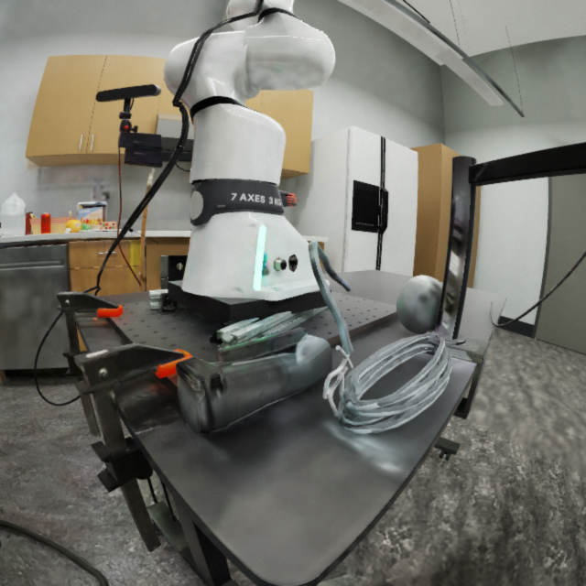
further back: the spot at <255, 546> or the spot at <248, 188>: The spot at <248, 188>
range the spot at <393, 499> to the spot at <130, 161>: 31.5 inches
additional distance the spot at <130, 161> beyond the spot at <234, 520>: 19.6 inches
